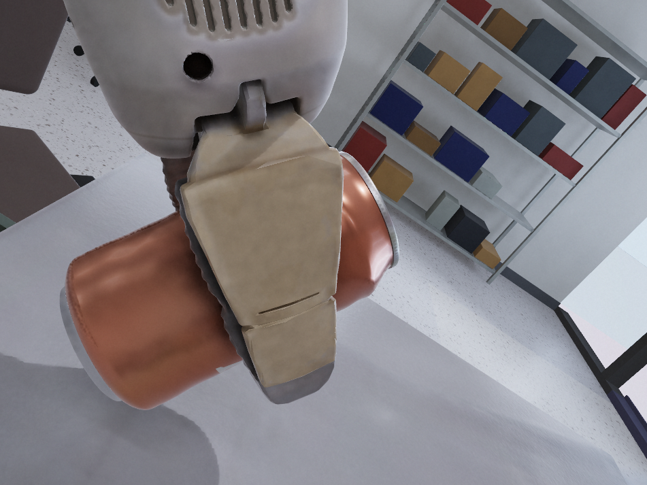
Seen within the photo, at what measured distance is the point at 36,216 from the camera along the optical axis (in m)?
0.358

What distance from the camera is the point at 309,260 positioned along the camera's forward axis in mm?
163

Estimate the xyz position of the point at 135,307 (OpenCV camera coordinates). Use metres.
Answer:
(-0.063, 0.022, 0.177)

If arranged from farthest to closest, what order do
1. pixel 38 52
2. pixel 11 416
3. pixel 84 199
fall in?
pixel 38 52, pixel 84 199, pixel 11 416

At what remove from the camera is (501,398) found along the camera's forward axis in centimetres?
56.4

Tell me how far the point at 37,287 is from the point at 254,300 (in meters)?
0.209

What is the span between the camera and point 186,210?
5.58 inches

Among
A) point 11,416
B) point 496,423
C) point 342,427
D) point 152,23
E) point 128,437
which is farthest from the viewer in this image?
point 496,423

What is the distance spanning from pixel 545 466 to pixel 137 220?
17.03 inches

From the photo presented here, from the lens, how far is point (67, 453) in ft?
0.795

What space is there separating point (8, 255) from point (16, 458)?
0.135 m

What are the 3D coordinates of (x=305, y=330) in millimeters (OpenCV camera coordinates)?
(-6, 29, 173)

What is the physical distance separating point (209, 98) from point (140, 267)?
0.250 feet

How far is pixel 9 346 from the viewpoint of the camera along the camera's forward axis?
10.57 inches

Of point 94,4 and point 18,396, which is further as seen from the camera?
point 18,396

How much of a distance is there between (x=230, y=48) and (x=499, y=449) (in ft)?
1.496

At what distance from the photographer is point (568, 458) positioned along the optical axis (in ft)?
1.780

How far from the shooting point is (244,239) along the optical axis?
0.496 ft

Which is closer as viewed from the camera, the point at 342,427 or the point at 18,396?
the point at 18,396

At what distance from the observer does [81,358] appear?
0.591ft

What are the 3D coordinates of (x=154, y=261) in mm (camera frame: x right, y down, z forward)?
(-58, 7, 182)
